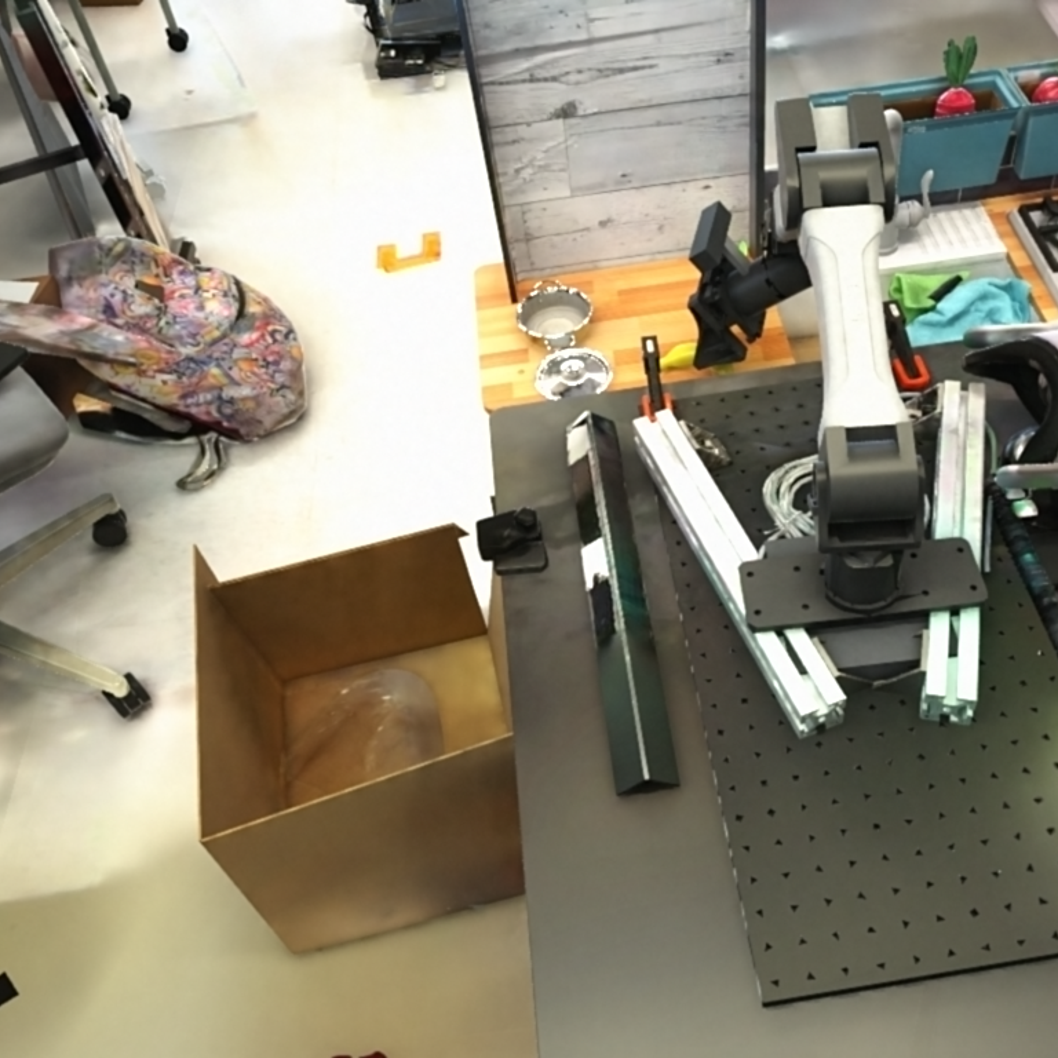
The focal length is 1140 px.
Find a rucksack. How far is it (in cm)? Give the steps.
Pixel: (226, 328)
Endpoints: (79, 420), (209, 265)
Size in pixels = sqrt((209 - 79)^2 + (420 - 265)^2) = 202 px
Physical size ≈ 40.9 cm
Depth = focal length * physical size / size in pixels = 1140 * 40.9 / 202 = 230.8 cm
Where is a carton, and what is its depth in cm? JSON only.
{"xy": [353, 820], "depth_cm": 136.2}
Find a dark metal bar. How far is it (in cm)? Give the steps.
Pixel: (598, 448)
Endpoints: (589, 606), (645, 597)
Size in pixels = sqrt((645 - 589)^2 + (606 - 597)^2) = 57 px
Physical size ≈ 5.2 cm
Depth = focal length * physical size / size in pixels = 1140 * 5.2 / 57 = 104.0 cm
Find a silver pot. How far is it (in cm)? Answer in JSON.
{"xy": [565, 310], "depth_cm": 152.0}
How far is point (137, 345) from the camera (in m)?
2.05
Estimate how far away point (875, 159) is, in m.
0.94
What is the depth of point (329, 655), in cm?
182.5
